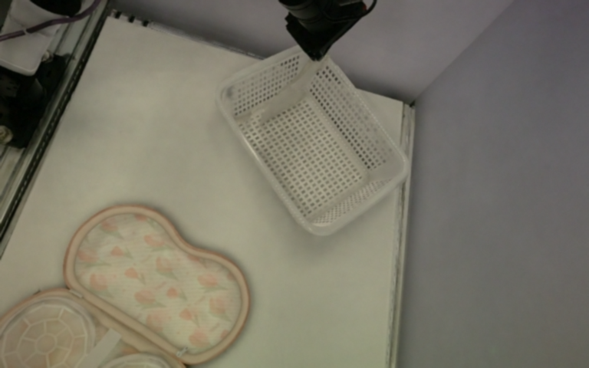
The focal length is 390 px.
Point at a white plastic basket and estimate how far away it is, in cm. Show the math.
Pixel: (224, 93)
Edge pixels: (261, 60), (366, 210)
Size in pixels = √((366 − 261)² + (210 − 60)²) = 183 px
Real size ≈ 35.6 cm
Depth = focal length × real size / size in pixels = 390 × 35.6 / 183 = 75.9 cm
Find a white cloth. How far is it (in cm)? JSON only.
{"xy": [284, 98], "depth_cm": 74.0}
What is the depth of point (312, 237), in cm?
78.1
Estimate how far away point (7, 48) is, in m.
0.55
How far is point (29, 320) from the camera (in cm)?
59.9
